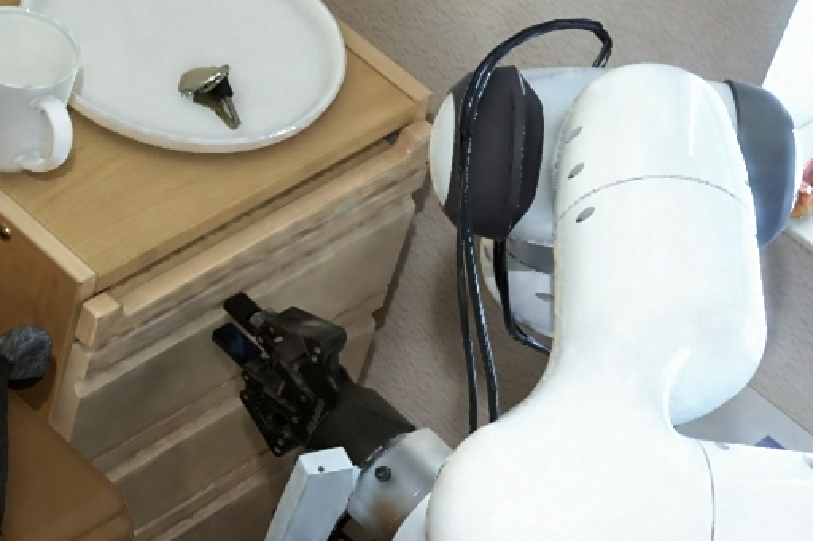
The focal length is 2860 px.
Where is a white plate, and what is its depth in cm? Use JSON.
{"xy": [220, 5], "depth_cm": 234.2}
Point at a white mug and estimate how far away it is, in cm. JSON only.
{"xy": [26, 77], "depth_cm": 217.8}
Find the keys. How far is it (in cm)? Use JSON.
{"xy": [210, 94], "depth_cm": 225.2}
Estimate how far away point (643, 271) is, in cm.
148.9
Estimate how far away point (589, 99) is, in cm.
158.6
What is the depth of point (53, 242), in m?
2.108
